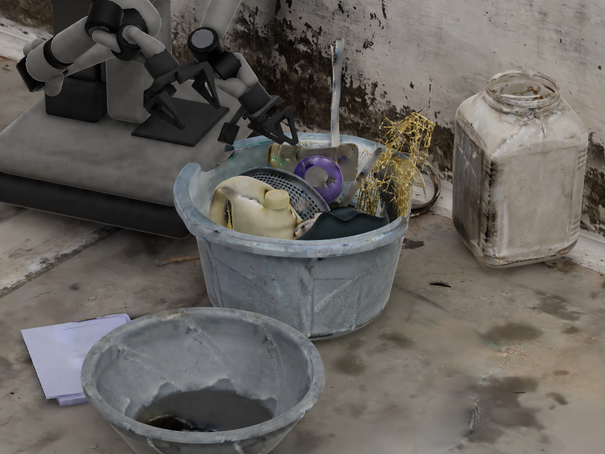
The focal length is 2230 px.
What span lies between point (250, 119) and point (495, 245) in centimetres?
58.8

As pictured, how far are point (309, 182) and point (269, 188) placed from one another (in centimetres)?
16.6

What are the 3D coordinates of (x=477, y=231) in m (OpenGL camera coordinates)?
(0.366, -0.009, -4.685)

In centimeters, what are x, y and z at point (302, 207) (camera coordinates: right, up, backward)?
(0.1, 4.0, -449.3)

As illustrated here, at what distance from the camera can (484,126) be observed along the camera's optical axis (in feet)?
15.063

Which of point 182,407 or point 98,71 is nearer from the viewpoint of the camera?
point 182,407

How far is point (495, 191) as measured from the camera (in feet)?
15.098

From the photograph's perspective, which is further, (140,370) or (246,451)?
(140,370)

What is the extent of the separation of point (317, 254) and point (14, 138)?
878 mm

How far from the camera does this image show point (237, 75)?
14.795 feet

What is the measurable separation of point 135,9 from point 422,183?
685 millimetres

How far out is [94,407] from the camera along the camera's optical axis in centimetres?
400.4

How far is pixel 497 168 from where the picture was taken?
4.575 meters

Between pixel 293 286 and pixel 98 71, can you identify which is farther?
pixel 98 71

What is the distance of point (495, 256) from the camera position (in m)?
4.683

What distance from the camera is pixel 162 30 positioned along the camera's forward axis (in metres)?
4.829

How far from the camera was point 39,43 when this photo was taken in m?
4.354
